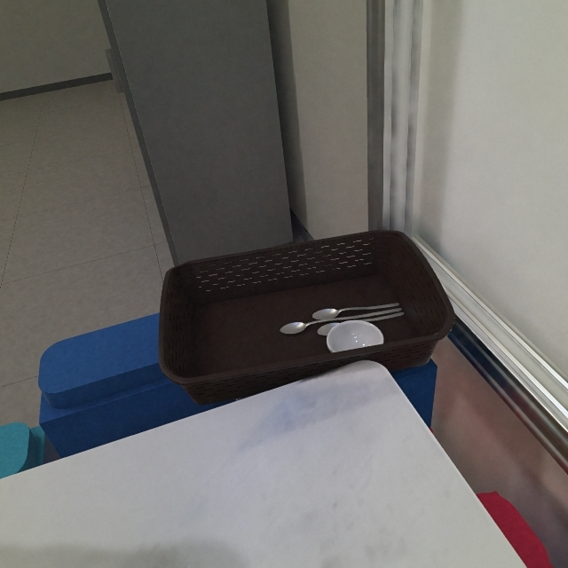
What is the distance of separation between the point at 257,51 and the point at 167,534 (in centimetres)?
135.3

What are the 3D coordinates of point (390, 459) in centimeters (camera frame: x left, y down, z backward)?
(-11.8, 19.5, -55.9)

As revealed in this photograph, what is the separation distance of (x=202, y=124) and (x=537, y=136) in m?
1.132

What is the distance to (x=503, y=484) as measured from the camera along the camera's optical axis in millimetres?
923

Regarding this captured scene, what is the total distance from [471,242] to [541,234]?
16.3 cm

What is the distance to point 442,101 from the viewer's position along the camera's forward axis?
79.0cm

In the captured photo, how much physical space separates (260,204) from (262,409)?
3.984 feet

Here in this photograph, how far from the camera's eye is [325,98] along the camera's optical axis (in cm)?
137.1

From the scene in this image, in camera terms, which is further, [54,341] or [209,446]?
[54,341]

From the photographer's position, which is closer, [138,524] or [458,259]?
[138,524]

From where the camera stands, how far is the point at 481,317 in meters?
0.732

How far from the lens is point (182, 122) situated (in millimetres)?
1526

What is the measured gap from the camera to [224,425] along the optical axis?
62.0 centimetres

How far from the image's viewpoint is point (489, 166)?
2.365 feet

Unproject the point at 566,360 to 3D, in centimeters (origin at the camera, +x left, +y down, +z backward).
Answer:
(-38.0, 10.3, -67.3)

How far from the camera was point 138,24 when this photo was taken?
1.349 m

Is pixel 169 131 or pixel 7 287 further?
pixel 7 287
